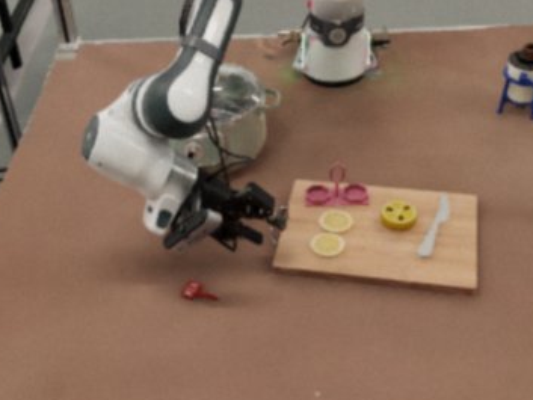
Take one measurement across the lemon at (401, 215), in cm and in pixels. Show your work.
Physical size ≈ 6.5 cm
Edge pixels: (380, 215), (418, 215)
Size in pixels = 418 − 380 = 38 px
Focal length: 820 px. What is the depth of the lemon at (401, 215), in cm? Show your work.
Distance from the camera = focal length × physical size ÷ size in pixels = 820 × 6.5 ÷ 38 = 140.3 cm
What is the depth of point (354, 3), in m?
1.721
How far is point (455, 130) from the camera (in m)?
1.675
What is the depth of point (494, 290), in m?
1.339
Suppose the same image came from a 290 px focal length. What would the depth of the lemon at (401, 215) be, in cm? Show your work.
Distance from the camera = focal length × physical size ÷ size in pixels = 290 × 6.5 ÷ 38 = 49.6 cm
